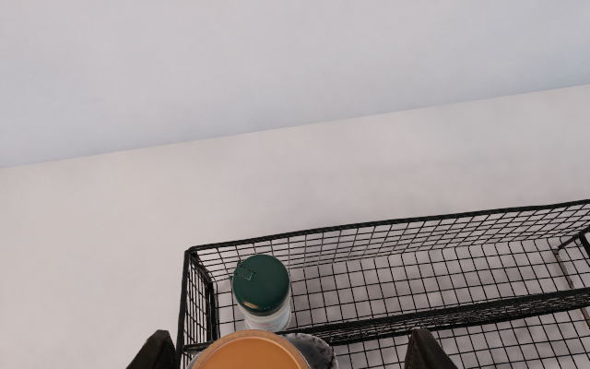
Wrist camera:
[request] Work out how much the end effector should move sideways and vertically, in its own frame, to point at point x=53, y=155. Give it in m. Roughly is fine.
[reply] left by 0.27, down by 0.06
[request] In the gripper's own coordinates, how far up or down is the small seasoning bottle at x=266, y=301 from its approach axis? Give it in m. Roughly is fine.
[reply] down by 0.06
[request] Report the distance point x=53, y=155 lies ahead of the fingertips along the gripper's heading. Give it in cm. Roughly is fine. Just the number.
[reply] 32
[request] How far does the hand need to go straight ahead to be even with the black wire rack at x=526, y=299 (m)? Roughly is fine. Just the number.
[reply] 0.08
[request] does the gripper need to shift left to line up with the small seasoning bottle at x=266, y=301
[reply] Yes
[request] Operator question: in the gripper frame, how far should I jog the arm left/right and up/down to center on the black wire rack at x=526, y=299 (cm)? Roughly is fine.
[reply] right by 14, down by 5
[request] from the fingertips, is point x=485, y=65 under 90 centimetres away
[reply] Yes
